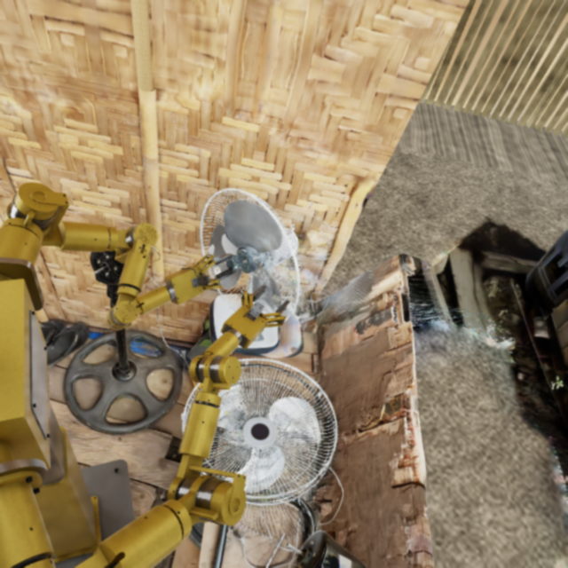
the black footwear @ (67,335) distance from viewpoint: 229 cm
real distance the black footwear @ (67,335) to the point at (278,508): 137 cm
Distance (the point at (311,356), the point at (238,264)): 57 cm
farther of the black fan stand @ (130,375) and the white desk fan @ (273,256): The black fan stand
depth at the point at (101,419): 210 cm
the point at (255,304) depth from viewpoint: 128 cm
